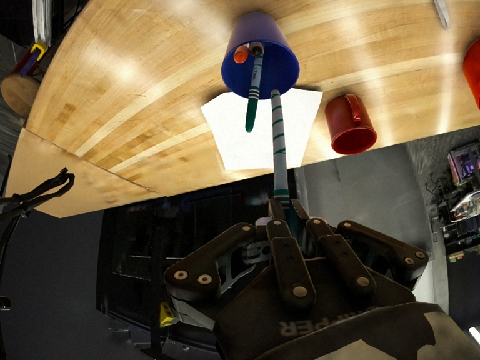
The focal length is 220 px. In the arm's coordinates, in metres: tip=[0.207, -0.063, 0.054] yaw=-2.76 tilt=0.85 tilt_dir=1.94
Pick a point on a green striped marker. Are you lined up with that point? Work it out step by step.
Green striped marker: at (279, 120)
Spot straight below the gripper: (282, 203)
Error right in the image: about -0.001 m
Error up in the image: about 0.024 m
Image right, in the arm's axes = (cos(yaw), sin(yaw)) = (cos(-2.76), sin(-2.76)) = (-0.928, -0.372)
Image up, in the arm's axes = (-sin(yaw), cos(yaw)) = (0.372, -0.928)
Move = error right * image right + error up * image up = -0.001 * (-0.928, -0.372) + 0.024 * (0.372, -0.928) = (0.010, -0.022) m
New position = tip + move = (0.207, -0.063) + (0.010, -0.022) = (0.217, -0.085) m
Length of the move = sqrt(0.010^2 + (-0.022)^2) = 0.024 m
Lined up (within 0.02 m)? 0.024 >= 0.02, so no
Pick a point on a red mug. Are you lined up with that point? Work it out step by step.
Red mug: at (354, 137)
Spot straight below the gripper: (282, 203)
Error right in the image: about 0.186 m
Error up in the image: about -0.150 m, ignoring height (the point only appears above the landing spot because of the viewpoint)
Image right, in the arm's axes = (cos(yaw), sin(yaw)) = (cos(-2.76), sin(-2.76)) = (-0.928, -0.372)
Image up, in the arm's axes = (-sin(yaw), cos(yaw)) = (0.372, -0.928)
Move = error right * image right + error up * image up = 0.186 * (-0.928, -0.372) + (-0.150) * (0.372, -0.928) = (-0.228, 0.070) m
New position = tip + move = (0.207, -0.063) + (-0.228, 0.070) = (-0.021, 0.007) m
Length of the move = sqrt((-0.228)^2 + 0.070^2) = 0.239 m
Lined up (within 0.02 m)? 0.239 >= 0.02, so no
